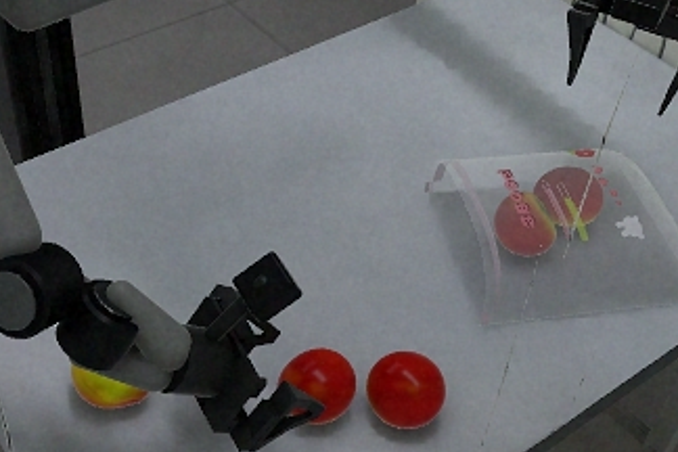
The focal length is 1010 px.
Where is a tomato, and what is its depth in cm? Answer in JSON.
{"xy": [411, 390], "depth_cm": 89.2}
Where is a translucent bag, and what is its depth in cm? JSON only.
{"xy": [534, 189], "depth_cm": 104.5}
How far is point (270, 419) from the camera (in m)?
0.811
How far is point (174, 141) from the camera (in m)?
1.200
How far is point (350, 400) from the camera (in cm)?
91.4
